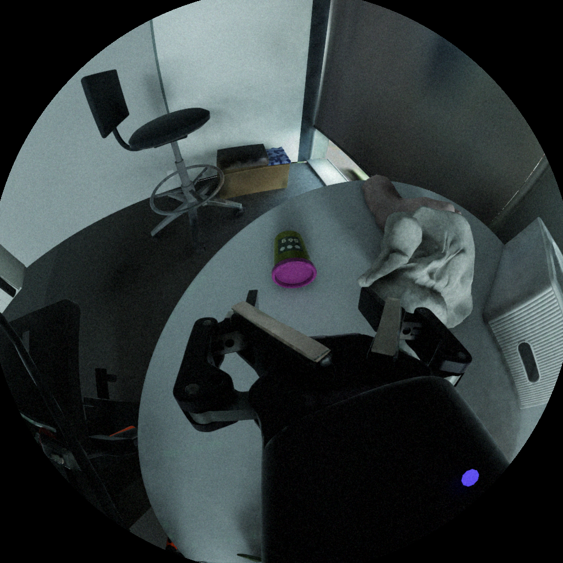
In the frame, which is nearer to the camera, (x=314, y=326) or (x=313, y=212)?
(x=314, y=326)

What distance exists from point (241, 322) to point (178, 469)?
0.217 metres

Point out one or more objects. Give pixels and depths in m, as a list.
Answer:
- white box (509, 300): 0.175 m
- green tub (294, 246): 0.218 m

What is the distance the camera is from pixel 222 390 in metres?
0.064

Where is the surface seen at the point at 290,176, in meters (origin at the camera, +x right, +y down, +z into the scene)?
(0.070, -0.866, 1.515)

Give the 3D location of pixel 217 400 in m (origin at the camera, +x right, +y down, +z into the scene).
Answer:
(-0.024, 0.044, 0.064)

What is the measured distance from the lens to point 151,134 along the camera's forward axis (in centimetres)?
56.2

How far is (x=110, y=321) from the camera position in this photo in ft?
2.979

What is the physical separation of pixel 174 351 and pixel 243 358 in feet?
0.461

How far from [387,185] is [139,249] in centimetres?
144.6

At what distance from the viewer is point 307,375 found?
7.1 centimetres

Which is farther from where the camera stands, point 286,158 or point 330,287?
point 286,158

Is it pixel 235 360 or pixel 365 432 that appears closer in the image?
pixel 365 432

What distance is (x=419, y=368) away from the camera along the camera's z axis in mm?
71

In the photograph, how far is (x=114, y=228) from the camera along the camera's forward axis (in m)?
1.237

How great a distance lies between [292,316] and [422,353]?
0.149 m

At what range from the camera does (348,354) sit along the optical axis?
86 mm

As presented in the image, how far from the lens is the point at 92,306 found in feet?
3.065
